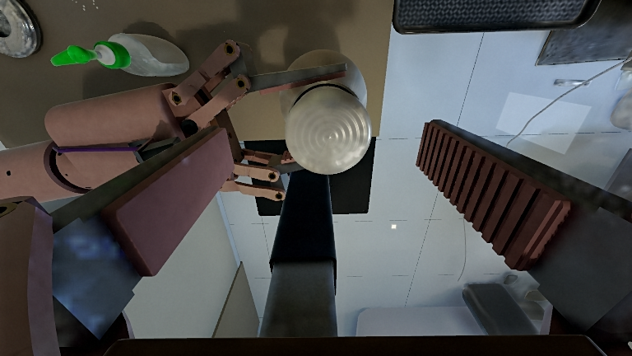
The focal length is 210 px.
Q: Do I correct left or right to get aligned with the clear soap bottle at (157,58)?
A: Left.
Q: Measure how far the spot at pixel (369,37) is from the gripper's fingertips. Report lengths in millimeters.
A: 344 millimeters.
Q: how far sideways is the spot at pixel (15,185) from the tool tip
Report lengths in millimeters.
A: 226 millimeters left.
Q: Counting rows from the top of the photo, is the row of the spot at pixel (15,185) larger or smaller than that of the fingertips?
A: Larger.
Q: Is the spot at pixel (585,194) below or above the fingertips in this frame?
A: Below.
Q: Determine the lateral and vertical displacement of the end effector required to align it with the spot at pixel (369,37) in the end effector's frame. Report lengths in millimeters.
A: 85 millimeters right, 63 millimeters up.
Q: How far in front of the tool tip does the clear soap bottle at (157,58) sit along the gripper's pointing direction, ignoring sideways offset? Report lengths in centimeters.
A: 23.7 centimeters.
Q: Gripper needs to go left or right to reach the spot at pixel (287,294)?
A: Left.
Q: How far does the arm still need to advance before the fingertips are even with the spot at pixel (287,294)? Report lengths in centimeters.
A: 12.7 centimeters.
